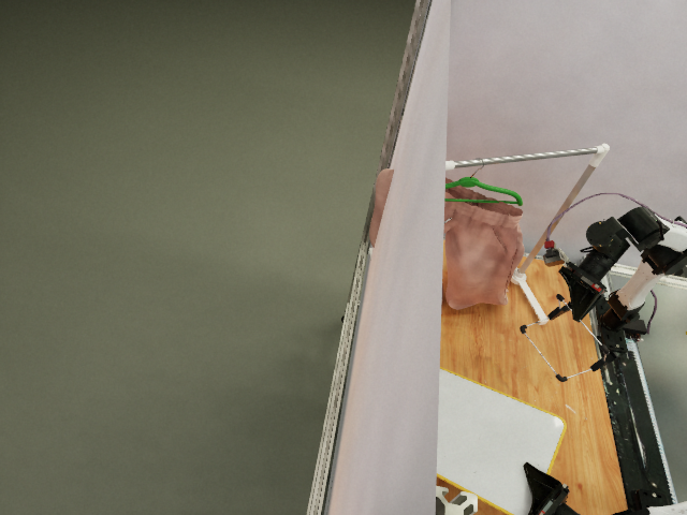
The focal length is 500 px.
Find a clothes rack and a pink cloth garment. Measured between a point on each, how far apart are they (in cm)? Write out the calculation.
Clothes rack: at (603, 148), depth ≈ 126.8 cm
Pink cloth garment: at (478, 252), depth ≈ 135.8 cm
Difference in the image plane ≈ 39.3 cm
Depth difference = 135.8 − 126.8 = 9.0 cm
Straight-line distance = √(difference in the image plane² + depth difference²) = √(39.3² + 9.0²) = 40.3 cm
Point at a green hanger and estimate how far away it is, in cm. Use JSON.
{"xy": [463, 182], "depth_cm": 122.1}
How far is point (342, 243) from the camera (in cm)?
272.3
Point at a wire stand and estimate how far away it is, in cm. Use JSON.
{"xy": [600, 364], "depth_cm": 120.9}
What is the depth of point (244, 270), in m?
2.517
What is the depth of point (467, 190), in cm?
129.9
